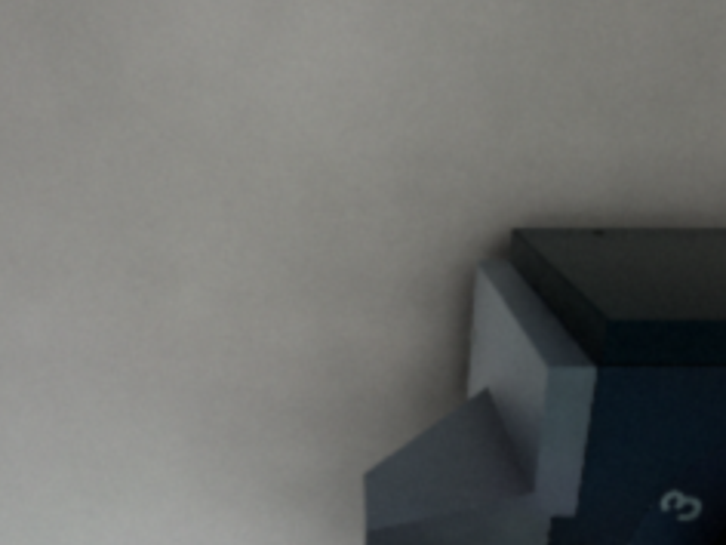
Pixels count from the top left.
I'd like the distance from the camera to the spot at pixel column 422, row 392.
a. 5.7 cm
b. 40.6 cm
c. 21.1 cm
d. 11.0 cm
c.

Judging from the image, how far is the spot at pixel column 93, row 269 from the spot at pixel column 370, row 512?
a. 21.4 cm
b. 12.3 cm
b.

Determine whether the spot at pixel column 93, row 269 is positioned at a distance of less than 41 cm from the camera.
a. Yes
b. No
a.

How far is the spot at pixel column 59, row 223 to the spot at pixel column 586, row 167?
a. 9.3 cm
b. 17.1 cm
b.

